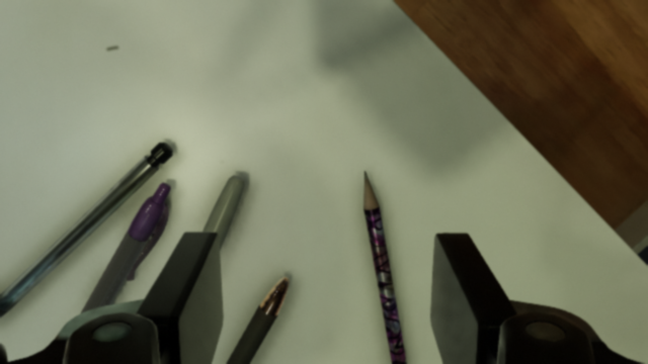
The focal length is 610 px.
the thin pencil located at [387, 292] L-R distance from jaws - 31 millimetres to the right
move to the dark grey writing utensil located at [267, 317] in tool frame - 29 millimetres to the left; 96 millimetres down; 152 millimetres forward
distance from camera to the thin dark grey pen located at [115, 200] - 291 millimetres
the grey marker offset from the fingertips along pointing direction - 155 millimetres
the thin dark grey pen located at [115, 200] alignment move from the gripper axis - 100 millimetres to the left; 35 millimetres down
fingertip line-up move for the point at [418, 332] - 49 millimetres to the right; 110 millimetres down
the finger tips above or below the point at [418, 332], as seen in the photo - above
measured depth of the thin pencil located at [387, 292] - 306 millimetres
